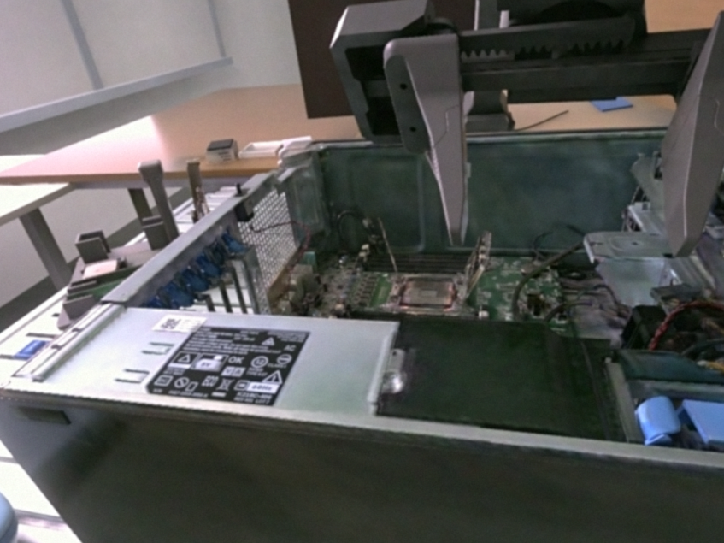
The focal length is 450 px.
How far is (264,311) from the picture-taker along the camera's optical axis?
0.43 m

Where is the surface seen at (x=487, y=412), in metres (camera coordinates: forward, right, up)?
(0.173, 0.048, -0.054)

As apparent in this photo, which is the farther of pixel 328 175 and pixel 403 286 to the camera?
pixel 328 175

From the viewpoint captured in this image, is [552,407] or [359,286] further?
[359,286]

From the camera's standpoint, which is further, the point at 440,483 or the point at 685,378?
the point at 685,378

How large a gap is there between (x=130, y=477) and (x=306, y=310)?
0.28 metres

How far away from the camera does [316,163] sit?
1.768ft

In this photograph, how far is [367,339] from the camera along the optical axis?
22.1 cm

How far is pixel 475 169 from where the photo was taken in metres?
0.51

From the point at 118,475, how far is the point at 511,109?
1706 millimetres

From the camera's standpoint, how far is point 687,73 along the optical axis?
0.17 m

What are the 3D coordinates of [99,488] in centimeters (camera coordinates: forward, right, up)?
(23.8, -13.6, -11.2)

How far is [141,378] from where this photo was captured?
0.701ft

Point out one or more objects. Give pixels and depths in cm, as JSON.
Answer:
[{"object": "white tray", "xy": [255, 151], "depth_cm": 141.8}, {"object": "expansion card", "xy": [196, 168], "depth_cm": 70.0}, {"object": "small box", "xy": [220, 150], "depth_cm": 140.4}]

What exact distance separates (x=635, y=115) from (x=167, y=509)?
1.63 metres

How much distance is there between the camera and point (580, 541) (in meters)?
0.17

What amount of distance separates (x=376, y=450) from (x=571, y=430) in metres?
0.07

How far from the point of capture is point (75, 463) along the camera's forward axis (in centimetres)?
22.9
